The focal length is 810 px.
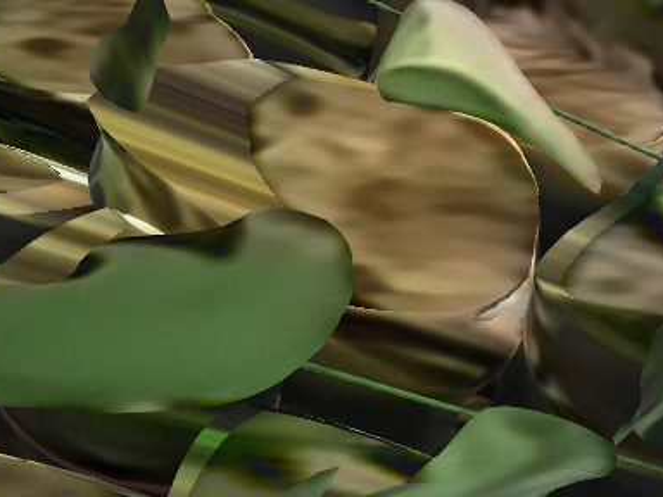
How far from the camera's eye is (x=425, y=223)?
0.357 m

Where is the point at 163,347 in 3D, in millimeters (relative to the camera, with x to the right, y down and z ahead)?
(-46, 27, 227)

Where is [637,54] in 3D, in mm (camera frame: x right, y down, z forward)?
(173, -110, 452)

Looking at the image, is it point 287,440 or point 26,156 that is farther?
point 26,156

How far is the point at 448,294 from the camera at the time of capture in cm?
33.4

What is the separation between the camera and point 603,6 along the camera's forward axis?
0.448 m

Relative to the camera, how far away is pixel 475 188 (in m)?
0.372

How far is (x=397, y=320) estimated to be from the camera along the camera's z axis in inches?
12.29

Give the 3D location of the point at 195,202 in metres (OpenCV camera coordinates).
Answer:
(-0.052, -0.018, 0.313)

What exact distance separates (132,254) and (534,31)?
0.319 m

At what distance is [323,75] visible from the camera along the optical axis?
0.390 meters

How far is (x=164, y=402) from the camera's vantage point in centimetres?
21.5

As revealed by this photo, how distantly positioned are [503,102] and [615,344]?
0.338 ft

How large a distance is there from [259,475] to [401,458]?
43 mm

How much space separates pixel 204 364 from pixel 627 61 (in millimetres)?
341

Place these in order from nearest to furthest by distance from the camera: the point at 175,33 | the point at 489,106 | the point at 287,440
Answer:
1. the point at 287,440
2. the point at 489,106
3. the point at 175,33

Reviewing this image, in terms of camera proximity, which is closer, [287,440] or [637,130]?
[287,440]

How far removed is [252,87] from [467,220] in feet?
0.382

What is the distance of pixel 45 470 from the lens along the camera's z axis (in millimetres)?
252

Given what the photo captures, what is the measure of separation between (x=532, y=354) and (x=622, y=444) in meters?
0.065

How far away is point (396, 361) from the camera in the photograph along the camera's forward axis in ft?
1.027

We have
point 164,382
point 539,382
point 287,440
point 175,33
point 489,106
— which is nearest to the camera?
point 164,382
